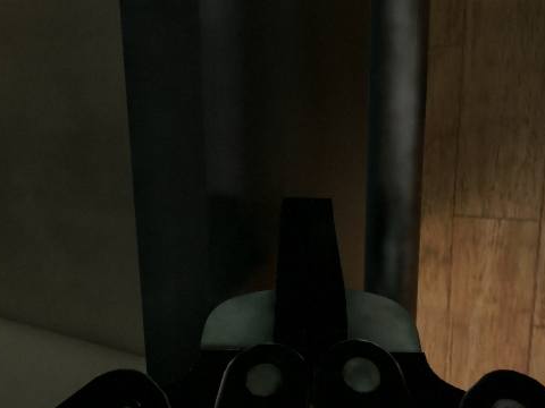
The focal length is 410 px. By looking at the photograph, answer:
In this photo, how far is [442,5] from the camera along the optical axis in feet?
2.239

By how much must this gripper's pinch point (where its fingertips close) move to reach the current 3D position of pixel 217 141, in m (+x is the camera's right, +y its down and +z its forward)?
(-0.019, -0.018, -0.018)

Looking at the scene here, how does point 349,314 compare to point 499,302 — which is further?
point 499,302

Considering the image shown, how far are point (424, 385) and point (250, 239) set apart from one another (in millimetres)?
48

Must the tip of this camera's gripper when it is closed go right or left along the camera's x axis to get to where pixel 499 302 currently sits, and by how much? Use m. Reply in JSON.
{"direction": "right", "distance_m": 0.395}

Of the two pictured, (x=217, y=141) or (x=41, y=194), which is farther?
(x=41, y=194)

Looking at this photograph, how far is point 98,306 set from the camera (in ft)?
0.940

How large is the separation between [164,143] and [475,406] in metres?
0.067

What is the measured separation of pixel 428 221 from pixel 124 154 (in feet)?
2.045

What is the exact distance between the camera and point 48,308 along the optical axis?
312mm

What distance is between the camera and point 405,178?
0.094 m

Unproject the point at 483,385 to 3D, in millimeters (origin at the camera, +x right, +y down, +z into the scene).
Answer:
(28, 24, 53)

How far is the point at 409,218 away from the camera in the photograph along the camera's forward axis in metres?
0.096

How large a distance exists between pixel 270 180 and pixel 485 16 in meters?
0.722

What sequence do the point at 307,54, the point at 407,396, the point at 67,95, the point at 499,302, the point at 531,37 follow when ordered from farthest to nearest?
the point at 499,302
the point at 531,37
the point at 67,95
the point at 307,54
the point at 407,396

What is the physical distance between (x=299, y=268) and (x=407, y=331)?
0.021 metres

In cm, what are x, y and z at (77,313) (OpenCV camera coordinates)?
(-13.5, 7.6, 29.7)

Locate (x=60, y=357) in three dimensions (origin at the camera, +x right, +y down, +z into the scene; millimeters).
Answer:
(-137, 100, 278)

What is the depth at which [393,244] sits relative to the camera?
0.096 metres

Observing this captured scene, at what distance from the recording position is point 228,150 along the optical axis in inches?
3.31

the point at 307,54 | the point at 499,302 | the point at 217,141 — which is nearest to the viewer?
the point at 217,141

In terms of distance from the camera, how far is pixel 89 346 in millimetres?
291

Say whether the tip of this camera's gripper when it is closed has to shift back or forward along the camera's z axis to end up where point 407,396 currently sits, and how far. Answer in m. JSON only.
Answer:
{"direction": "back", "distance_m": 0.046}

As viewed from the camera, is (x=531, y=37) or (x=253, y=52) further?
(x=531, y=37)

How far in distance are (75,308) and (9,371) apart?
0.166 feet

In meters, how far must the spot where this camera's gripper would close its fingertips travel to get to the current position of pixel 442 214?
0.703

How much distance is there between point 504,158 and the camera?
2.208 ft
